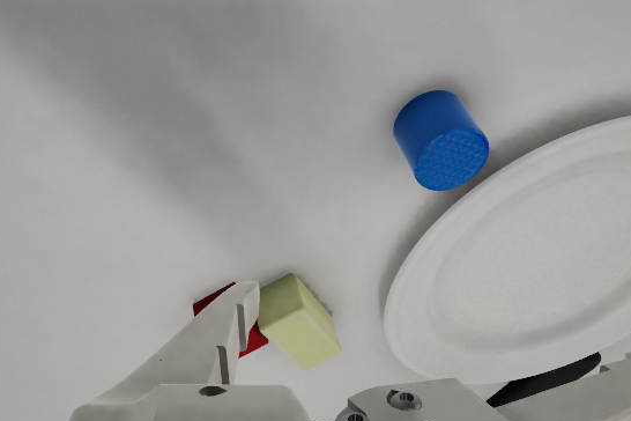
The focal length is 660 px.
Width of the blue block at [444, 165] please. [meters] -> 0.025m.
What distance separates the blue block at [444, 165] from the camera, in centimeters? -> 21.4cm.
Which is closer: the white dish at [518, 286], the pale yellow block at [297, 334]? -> The pale yellow block.
